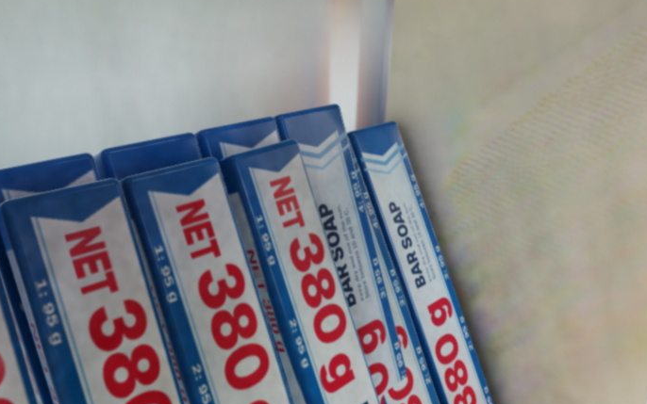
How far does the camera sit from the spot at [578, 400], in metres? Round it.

0.46 m.

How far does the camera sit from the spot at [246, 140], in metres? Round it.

0.37 m.

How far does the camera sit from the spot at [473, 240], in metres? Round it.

0.49 m.

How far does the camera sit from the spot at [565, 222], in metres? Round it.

0.43 m.

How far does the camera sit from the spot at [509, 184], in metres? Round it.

0.45 m.

